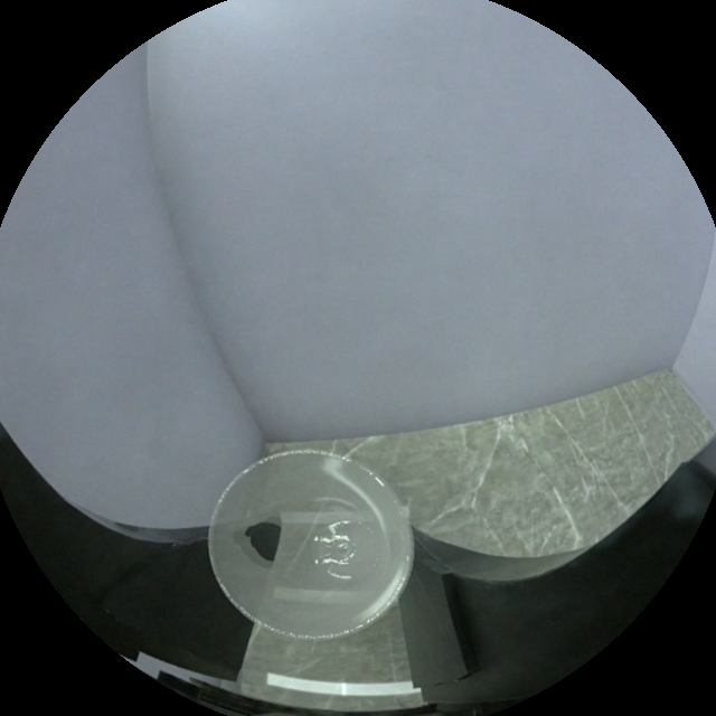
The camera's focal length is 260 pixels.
deeper object, point (318,426) vs the clear stemmed glass at (337,568) ... Point (318,426)
deeper object, point (564,444) vs point (457,219) ... Point (564,444)
deeper object, point (429,91) vs point (185,264) ... Point (185,264)
straight-line distance point (358,204) to the clear stemmed glass at (337,568) ... 0.308 meters
